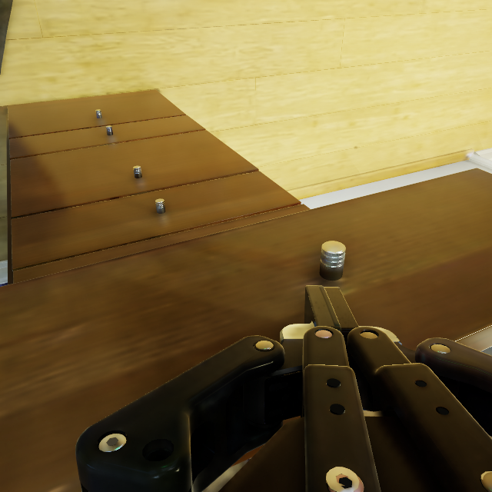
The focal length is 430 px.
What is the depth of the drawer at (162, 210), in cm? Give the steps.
Physical span ~ 34.7 cm
Opposite edges: (11, 245), (277, 184)
Apparent span = sqrt((277 - 11)**2 + (245 - 184)**2) = 273 px
Distance = focal length * physical span / apparent span = 430 * 34.7 / 273 = 54.7 cm
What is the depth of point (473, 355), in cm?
11.5
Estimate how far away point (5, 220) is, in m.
1.130
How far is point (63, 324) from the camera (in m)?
0.183
